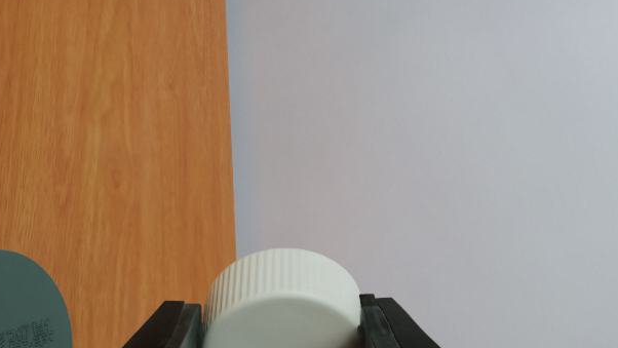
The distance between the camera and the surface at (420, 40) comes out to 0.599 m.
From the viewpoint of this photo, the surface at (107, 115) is 0.412 m away.
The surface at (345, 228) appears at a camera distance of 0.555 m.
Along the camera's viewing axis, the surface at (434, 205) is 0.534 m out.
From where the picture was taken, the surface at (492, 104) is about 0.549 m away.
